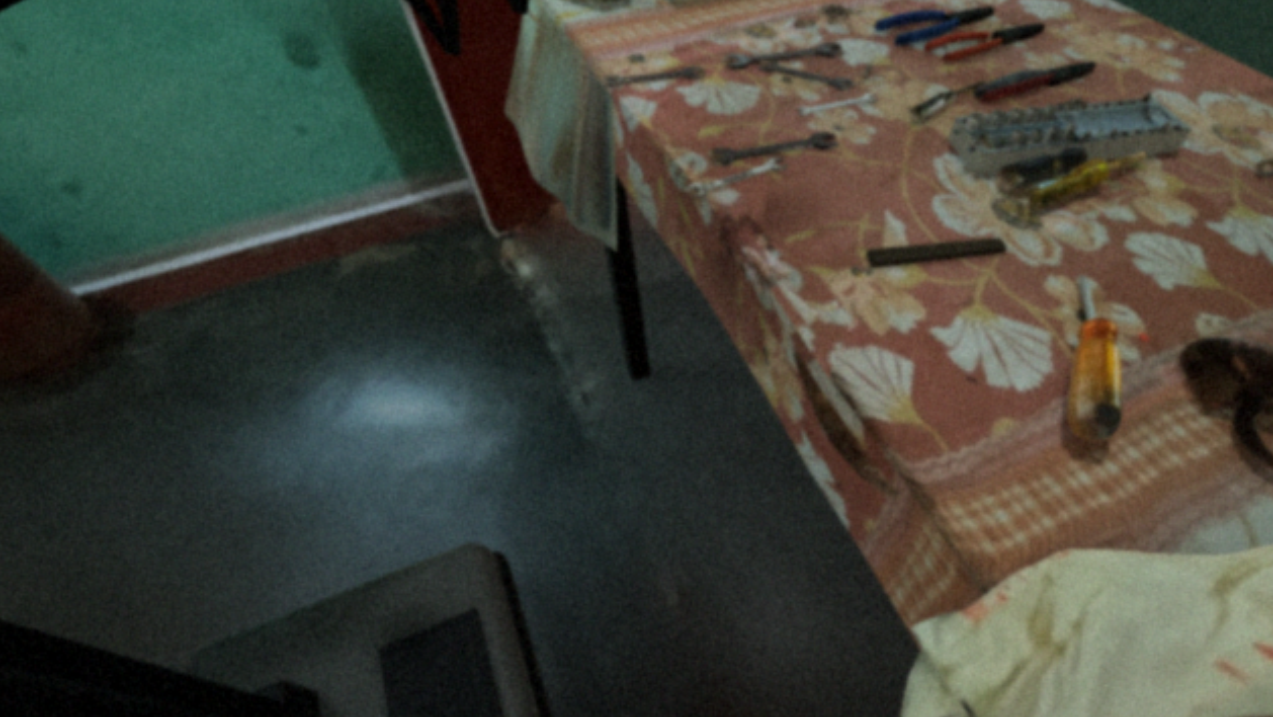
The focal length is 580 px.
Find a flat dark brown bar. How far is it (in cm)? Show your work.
Location: (980, 248)
Endpoints: (868, 258), (1005, 246)
Size in the image = √((1005 − 868)² + (258 − 246)²) = 138 px
Real size ≈ 11.2 cm
Distance = focal length × real size ÷ size in the image = 580 × 11.2 ÷ 138 = 47.1 cm
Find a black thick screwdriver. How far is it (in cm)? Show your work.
Location: (1077, 156)
Endpoints: (998, 181), (1088, 155)
Size in the image = √((1088 − 998)² + (181 − 155)²) = 94 px
Real size ≈ 8.5 cm
Distance = focal length × real size ÷ size in the image = 580 × 8.5 ÷ 94 = 52.4 cm
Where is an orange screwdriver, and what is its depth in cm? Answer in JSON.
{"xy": [1101, 402], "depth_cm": 34.6}
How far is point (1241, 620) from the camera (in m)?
0.23
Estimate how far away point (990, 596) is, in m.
0.30
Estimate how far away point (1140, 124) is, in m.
0.56
